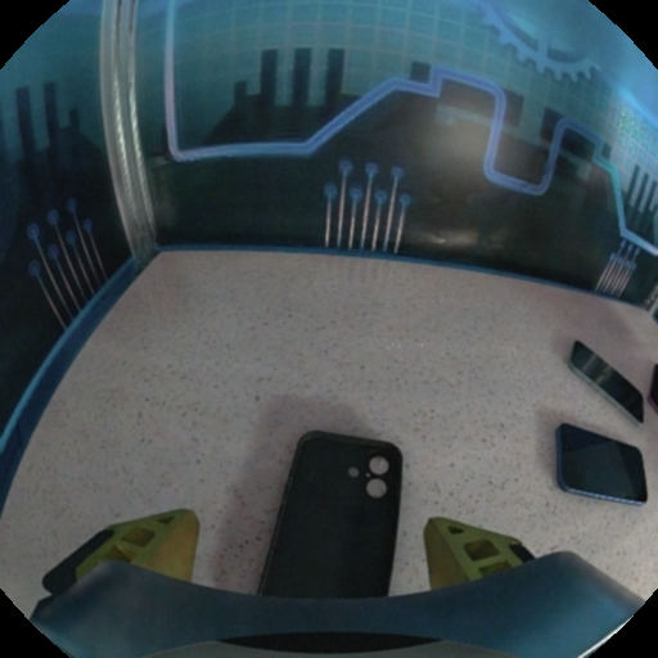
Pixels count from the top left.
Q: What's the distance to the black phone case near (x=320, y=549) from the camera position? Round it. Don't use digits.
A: Fourteen centimetres
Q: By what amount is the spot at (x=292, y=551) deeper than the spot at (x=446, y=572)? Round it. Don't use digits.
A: Seven centimetres
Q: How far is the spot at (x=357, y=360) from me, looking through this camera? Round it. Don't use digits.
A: Twenty-six centimetres
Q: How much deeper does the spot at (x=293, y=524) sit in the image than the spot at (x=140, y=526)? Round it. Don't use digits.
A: Eight centimetres
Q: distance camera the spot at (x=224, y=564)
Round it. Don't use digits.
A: Thirteen centimetres
